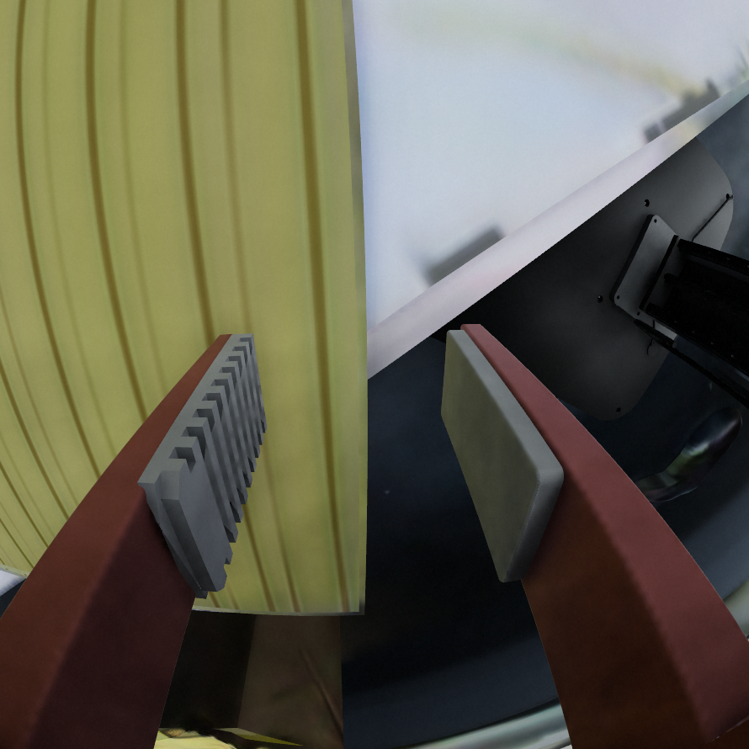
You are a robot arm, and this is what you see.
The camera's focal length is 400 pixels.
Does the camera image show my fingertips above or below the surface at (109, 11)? Below
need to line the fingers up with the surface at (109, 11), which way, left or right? Left
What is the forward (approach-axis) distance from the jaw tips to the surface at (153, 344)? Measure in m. 0.025 metres
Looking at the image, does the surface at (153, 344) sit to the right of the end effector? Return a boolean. False
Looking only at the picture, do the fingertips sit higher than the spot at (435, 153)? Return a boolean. False
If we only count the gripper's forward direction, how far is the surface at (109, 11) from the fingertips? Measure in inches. 1.0 inches
